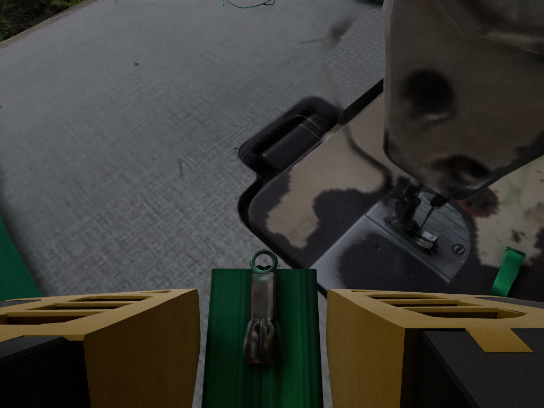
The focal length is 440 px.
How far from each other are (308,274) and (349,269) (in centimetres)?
15.7

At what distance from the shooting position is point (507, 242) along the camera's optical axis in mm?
264

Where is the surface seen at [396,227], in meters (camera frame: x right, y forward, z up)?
(0.076, 0.266, -0.014)

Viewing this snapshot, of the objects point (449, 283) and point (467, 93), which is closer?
point (467, 93)

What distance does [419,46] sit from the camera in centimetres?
15.3

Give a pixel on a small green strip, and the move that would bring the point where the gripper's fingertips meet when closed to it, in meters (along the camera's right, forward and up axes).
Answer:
[508,274], offset (0.136, 0.153, -0.017)

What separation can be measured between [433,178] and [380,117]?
13.7 centimetres

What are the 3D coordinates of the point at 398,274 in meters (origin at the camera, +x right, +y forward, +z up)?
(0.073, 0.253, -0.041)

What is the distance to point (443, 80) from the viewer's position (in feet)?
0.496

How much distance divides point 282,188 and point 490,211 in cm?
13.2

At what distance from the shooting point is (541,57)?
124 millimetres

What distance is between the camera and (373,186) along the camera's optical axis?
28.6 centimetres

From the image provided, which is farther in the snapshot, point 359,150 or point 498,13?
point 359,150

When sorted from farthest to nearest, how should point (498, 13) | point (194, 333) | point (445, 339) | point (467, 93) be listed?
point (467, 93) → point (498, 13) → point (194, 333) → point (445, 339)

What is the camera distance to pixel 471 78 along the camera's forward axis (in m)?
0.144

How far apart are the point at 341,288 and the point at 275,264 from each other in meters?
0.157

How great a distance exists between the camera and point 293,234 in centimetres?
26.8

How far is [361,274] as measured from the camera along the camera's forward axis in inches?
9.97
